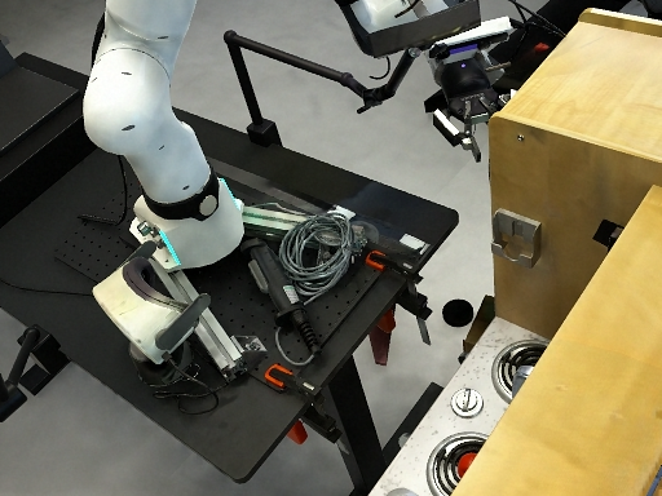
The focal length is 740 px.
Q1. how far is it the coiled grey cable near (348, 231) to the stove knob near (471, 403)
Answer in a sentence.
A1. The real-world distance between the coiled grey cable near (348, 231) and the stove knob near (471, 403) is approximately 0.34m.

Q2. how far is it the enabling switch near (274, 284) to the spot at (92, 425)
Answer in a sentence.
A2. The real-world distance between the enabling switch near (274, 284) and the spot at (92, 425) is approximately 1.06m.

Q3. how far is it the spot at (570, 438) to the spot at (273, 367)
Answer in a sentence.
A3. The real-world distance between the spot at (570, 438) and the spot at (273, 367) is approximately 0.54m.

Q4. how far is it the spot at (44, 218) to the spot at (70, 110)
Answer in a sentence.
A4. The real-world distance between the spot at (44, 218) and the spot at (70, 110) is approximately 0.26m.

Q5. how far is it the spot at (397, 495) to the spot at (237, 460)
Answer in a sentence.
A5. The real-world distance between the spot at (397, 495) and the spot at (237, 460) is approximately 0.26m.

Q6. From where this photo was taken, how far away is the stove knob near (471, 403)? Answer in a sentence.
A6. The stove knob near (471, 403) sits 1.21m from the camera.

